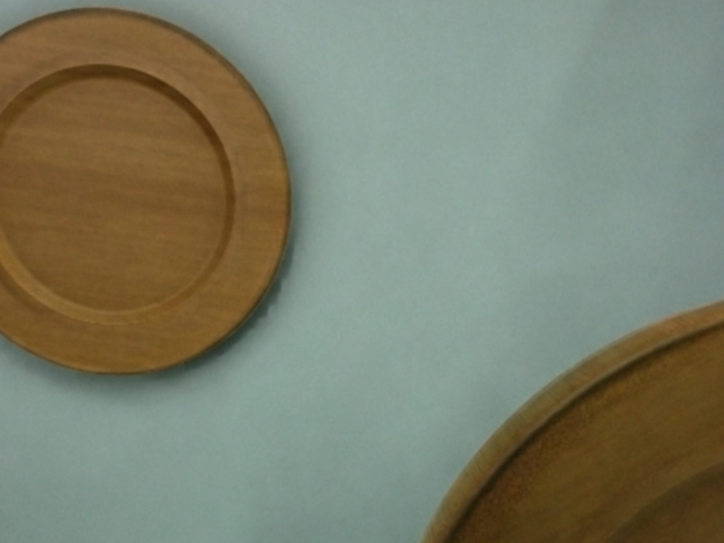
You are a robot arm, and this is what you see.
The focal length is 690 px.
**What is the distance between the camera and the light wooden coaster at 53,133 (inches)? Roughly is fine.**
7 inches

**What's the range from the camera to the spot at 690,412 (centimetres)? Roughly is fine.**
6 centimetres

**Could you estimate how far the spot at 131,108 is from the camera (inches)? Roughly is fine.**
7 inches

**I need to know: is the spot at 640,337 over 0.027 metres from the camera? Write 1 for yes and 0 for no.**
1

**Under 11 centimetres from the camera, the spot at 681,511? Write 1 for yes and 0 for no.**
1

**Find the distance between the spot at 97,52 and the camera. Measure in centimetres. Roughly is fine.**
18 centimetres

